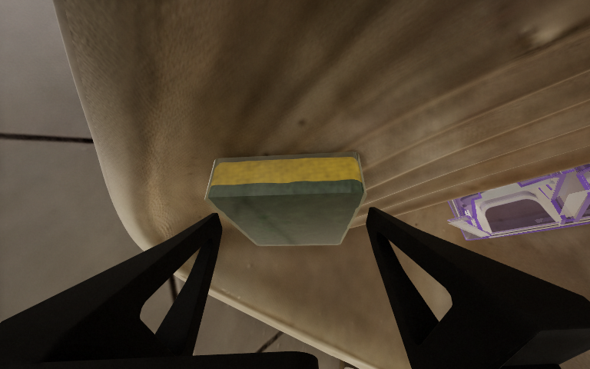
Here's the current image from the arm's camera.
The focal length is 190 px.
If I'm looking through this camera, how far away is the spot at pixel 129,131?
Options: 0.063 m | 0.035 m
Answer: 0.063 m
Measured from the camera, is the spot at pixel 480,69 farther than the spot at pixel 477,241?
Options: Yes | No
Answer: No
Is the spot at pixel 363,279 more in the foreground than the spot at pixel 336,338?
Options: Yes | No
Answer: No
